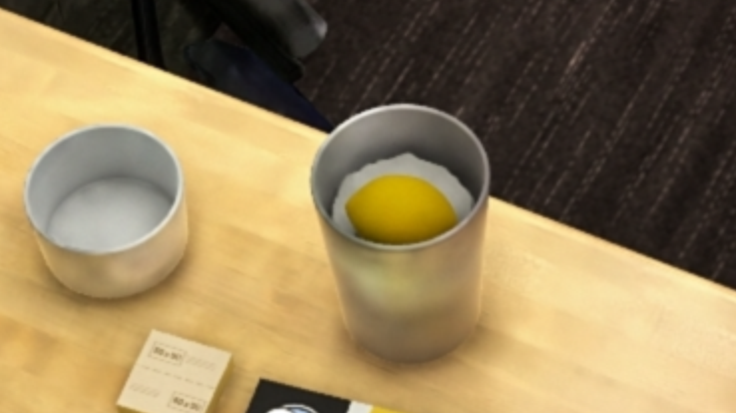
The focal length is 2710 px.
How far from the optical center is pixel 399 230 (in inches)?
52.15

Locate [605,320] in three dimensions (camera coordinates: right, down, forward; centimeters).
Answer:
(12.5, 6.0, 143.5)

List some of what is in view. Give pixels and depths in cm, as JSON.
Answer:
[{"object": "toy lemon", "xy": [405, 202], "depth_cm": 132.4}, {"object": "low light gray container", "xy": [106, 236], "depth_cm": 148.2}, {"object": "tall gray cup", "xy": [421, 292], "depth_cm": 136.0}]

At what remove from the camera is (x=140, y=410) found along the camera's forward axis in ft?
4.614

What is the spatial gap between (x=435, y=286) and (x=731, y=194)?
1.392 meters

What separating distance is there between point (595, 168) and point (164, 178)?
1307 mm

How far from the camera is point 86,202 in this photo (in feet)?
4.908

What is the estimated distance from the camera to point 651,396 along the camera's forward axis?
140.7cm

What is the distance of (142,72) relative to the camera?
155.2 centimetres

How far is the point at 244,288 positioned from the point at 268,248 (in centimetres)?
2.8

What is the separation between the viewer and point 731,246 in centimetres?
267.5

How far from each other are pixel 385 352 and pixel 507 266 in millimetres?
90

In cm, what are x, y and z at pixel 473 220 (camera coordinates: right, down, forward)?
(5.2, 0.7, 133.5)

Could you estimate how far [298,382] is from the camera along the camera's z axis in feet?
4.675

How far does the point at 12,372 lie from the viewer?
1439 millimetres
